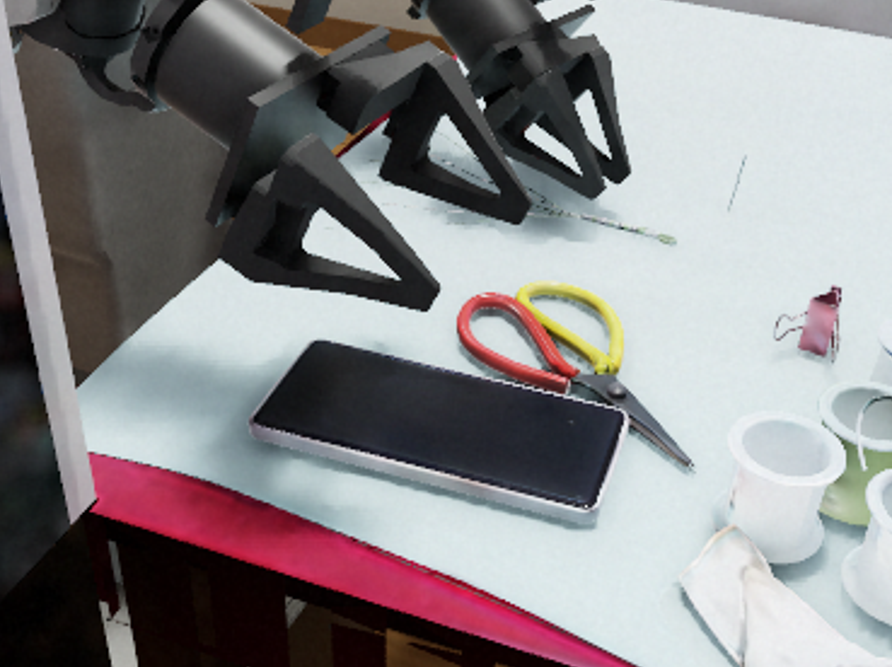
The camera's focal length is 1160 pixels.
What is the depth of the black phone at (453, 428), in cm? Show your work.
Real size ≈ 16.6 cm
Edges: (275, 382), (613, 470)
Size in the image = √((613 - 275)² + (470 - 382)²) = 349 px
Distance = focal length · real size / size in the image = 1160 · 16.6 / 349 = 55.2 cm
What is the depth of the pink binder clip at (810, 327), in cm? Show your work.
Real size ≈ 3.4 cm
Edges: (802, 349), (826, 292)
Size in the image = √((826 - 802)² + (349 - 292)²) = 62 px
Distance = focal length · real size / size in the image = 1160 · 3.4 / 62 = 63.6 cm
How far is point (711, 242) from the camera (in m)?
0.71
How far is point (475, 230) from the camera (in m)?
0.71
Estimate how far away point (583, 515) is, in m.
0.50
